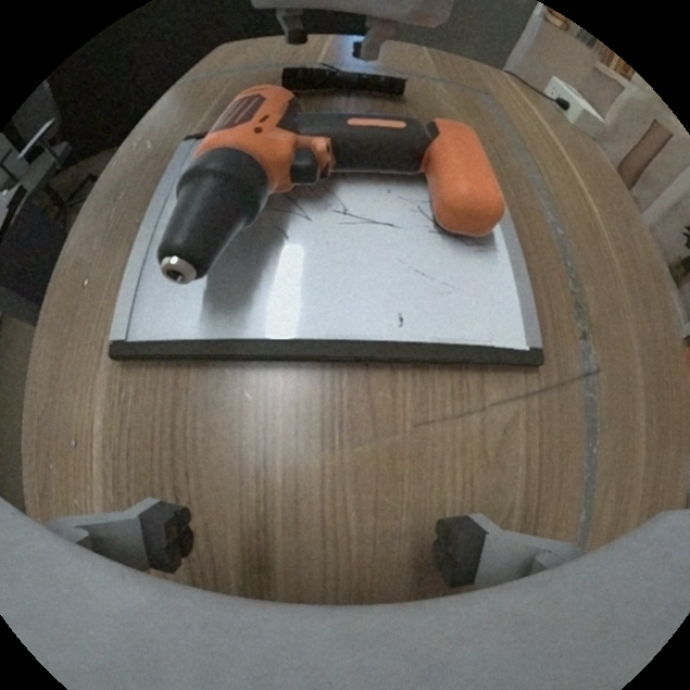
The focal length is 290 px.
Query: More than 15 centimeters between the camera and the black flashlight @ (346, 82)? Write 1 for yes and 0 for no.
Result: 1
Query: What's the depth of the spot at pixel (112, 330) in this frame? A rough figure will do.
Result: 14 centimeters, roughly.
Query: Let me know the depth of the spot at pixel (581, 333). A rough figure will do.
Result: Approximately 18 centimeters.
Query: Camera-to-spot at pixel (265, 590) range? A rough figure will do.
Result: That's 12 centimeters.
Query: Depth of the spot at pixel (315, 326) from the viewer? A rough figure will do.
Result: 15 centimeters.
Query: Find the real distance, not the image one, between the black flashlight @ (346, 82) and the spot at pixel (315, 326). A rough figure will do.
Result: Just about 29 centimeters.
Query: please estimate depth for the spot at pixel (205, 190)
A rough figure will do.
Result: Maybe 11 centimeters.
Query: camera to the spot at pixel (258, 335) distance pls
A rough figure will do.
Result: It's 15 centimeters away.
